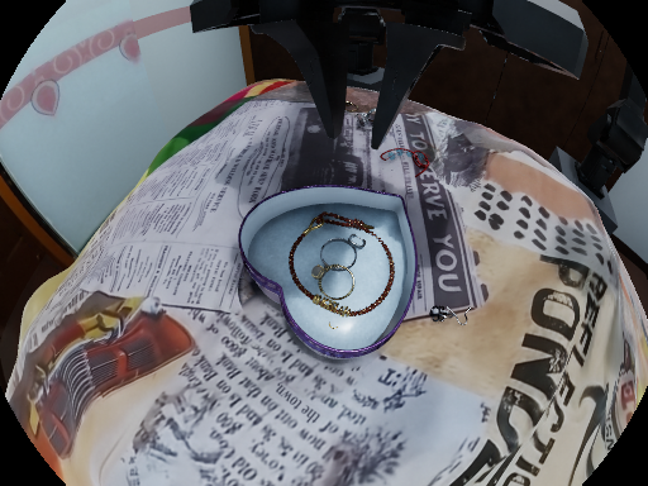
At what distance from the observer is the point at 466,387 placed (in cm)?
9.7

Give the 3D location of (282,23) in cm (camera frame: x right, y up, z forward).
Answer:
(-1.7, 9.3, 7.3)

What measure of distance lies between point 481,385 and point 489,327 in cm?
3.8

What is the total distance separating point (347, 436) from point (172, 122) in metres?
1.464

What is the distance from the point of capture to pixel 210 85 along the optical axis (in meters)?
1.140

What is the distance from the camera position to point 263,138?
232 mm

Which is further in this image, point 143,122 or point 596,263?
point 143,122

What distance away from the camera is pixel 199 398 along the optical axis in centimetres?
9.8

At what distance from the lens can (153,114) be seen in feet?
2.911

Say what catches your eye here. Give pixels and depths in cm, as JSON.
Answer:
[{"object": "red cord bracelet", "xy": [399, 152], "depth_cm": 20.5}, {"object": "purple heart-shaped box", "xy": [310, 196], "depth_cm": 16.1}, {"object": "red braided bracelet", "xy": [330, 308], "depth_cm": 12.4}]

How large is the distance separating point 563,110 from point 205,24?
1478mm

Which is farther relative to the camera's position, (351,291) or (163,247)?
(163,247)

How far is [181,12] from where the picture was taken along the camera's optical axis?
679 millimetres

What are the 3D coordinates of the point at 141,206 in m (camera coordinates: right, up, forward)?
(-0.177, 0.035, 0.189)

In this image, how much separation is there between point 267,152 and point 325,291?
158 millimetres

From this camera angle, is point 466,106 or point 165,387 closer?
point 165,387

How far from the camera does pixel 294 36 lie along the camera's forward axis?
81 mm

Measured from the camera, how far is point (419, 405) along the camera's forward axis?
0.096m
